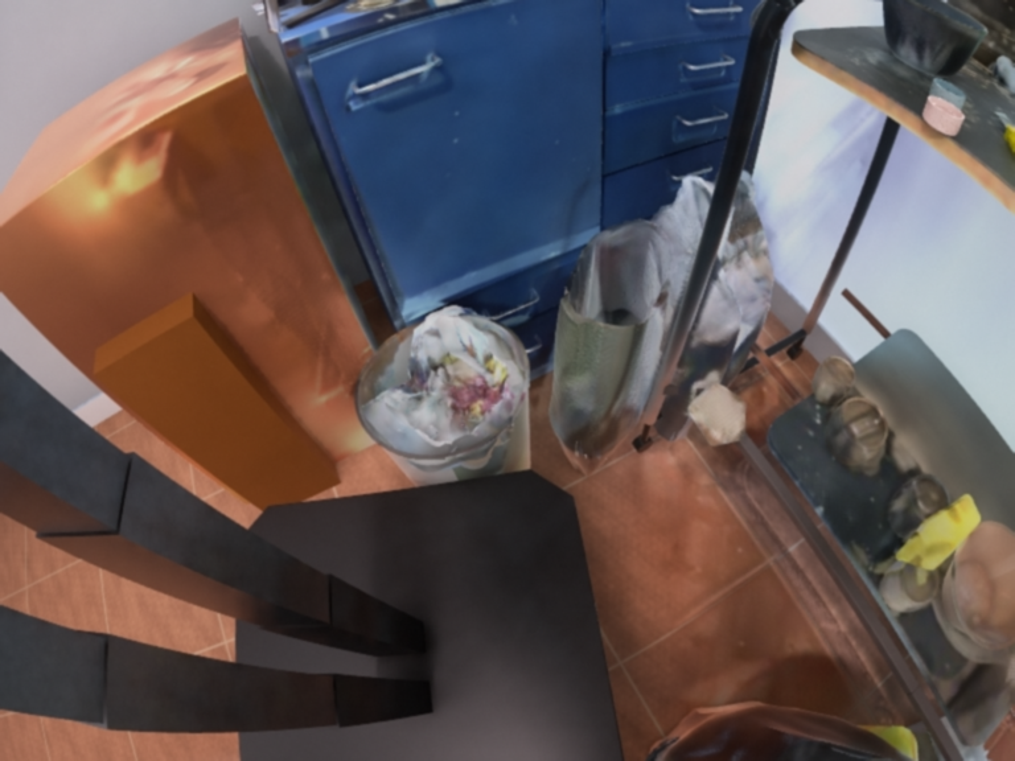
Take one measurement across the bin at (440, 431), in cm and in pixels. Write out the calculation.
Actual size ≈ 29.3 cm
Edge pixels: (355, 409), (529, 380)
Apparent size = √((529 - 355)² + (409 - 380)²) = 176 px
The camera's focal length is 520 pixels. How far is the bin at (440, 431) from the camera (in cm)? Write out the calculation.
Depth = focal length × actual size / apparent size = 520 × 29.3 / 176 = 86.6 cm
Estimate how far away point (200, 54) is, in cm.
61.1
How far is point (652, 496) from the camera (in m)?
1.062
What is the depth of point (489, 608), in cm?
73.4
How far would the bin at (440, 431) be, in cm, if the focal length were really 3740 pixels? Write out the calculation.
Depth = focal length × actual size / apparent size = 3740 × 29.3 / 176 = 622.6 cm
